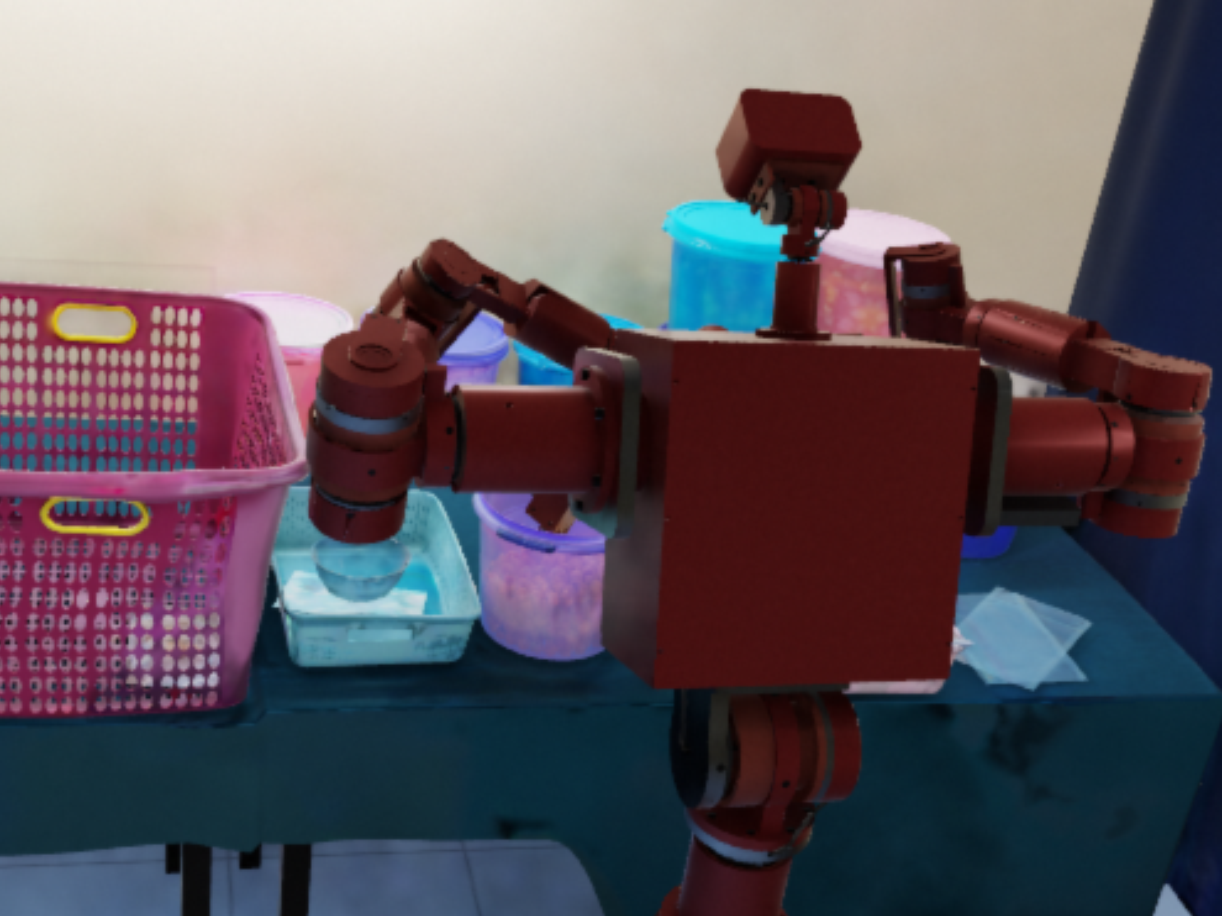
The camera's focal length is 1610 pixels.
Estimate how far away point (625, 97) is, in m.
2.41
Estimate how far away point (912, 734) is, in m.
1.98
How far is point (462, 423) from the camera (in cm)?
137.0
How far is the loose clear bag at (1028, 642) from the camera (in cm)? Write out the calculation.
Physical size: about 13.4 cm
Edge pixels: (965, 619), (1063, 656)
Size in the image = sqrt((1063 - 965)^2 + (656 - 619)^2) = 105 px
Depth = focal length * physical size / size in the image = 1610 * 13.4 / 105 = 205.5 cm
